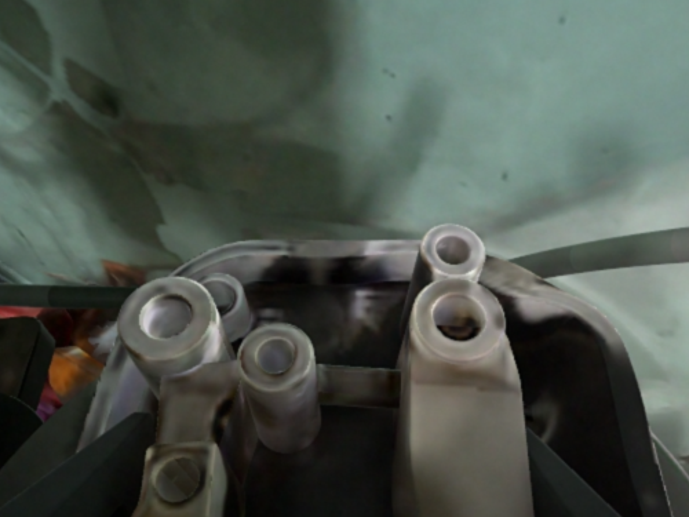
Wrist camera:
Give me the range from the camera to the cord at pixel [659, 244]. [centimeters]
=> 15.1
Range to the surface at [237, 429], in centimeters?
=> 10.7
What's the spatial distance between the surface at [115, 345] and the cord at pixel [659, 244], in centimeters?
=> 13.2
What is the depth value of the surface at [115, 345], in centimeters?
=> 12.6
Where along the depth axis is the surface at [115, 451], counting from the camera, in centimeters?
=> 9.1
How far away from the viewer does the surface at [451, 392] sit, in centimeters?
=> 9.8
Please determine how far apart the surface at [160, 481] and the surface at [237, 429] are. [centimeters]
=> 1.9
